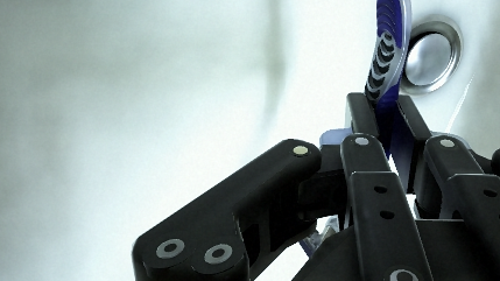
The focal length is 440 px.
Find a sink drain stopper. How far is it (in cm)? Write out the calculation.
Pixel: (420, 58)
Endpoints: (411, 81), (442, 35)
Apparent size = √((442 − 411)² + (81 − 35)²) = 55 px
Real size ≈ 3.6 cm
Distance from the camera = focal length × real size / apparent size = 440 × 3.6 / 55 = 28.8 cm
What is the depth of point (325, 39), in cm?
24.3
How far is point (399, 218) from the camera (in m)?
0.091
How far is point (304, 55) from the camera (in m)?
0.238
